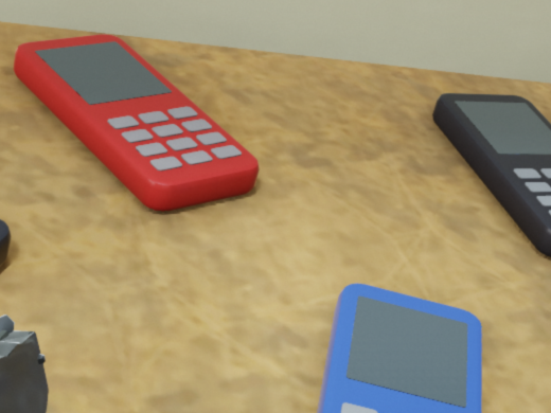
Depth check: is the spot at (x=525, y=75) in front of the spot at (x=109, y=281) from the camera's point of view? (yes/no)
no
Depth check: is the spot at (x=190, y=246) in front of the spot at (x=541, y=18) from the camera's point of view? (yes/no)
yes
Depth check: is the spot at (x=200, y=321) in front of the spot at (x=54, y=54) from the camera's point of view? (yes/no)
yes
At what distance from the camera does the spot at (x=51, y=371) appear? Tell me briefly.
Close to 38.3 centimeters.
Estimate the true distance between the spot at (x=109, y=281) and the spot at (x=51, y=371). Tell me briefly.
Somewhere around 5.0 centimeters.
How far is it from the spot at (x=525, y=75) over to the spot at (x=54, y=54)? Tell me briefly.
~27.7 centimeters
